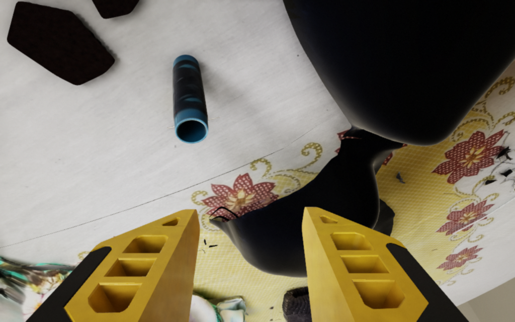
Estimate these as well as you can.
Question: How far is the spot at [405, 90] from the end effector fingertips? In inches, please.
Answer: 3.4 inches.

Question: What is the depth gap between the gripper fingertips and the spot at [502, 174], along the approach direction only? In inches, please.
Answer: 6.4 inches.

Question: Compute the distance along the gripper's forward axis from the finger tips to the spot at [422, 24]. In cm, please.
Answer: 3.7 centimetres.

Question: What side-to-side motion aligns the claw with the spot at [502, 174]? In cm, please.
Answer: 25.6 centimetres to the right.

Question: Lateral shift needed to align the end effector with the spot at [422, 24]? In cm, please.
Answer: 6.3 centimetres to the right.

